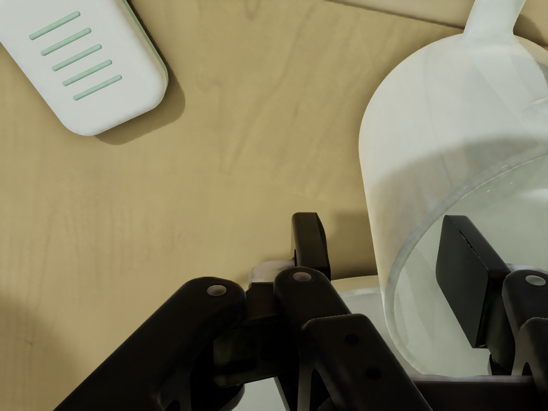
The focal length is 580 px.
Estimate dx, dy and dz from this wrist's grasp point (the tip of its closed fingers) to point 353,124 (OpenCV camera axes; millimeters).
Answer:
(1, -43, 60)

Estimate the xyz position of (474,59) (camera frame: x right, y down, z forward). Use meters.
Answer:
(0.061, -0.045, 0.177)

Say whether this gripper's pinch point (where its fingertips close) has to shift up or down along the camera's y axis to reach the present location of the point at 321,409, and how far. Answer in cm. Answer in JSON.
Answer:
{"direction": "down", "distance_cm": 2.2}

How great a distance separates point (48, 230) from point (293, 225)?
146 mm

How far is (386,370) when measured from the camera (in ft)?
0.295

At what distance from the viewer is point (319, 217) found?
260 mm

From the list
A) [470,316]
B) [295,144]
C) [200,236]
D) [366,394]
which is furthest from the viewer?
[200,236]

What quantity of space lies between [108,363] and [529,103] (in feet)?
0.377

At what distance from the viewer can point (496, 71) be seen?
0.165 meters

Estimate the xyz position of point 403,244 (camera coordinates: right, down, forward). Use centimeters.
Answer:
(3.2, 1.0, 14.3)

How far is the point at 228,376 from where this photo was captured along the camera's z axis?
0.398 feet

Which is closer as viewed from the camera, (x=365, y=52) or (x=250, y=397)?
(x=365, y=52)

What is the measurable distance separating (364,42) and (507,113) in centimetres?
8.3

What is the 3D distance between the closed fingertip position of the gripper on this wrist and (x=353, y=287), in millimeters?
91

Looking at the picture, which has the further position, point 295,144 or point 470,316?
point 295,144

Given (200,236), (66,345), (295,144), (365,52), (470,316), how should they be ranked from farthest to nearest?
(66,345) > (200,236) > (295,144) > (365,52) > (470,316)

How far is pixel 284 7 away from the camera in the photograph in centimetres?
20.6

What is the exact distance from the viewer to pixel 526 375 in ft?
0.333

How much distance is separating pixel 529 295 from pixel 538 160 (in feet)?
0.417

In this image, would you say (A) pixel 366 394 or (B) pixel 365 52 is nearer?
(A) pixel 366 394

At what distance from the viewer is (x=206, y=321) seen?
109mm

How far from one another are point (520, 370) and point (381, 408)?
38 mm

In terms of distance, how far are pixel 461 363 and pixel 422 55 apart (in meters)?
0.102

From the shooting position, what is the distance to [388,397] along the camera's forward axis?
0.084 m

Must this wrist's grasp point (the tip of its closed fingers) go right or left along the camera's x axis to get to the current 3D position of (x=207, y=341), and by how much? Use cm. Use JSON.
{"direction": "left", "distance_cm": 4.3}

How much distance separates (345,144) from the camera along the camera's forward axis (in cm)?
23.9

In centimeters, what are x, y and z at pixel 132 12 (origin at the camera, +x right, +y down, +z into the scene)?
(-4.9, -6.7, 20.0)
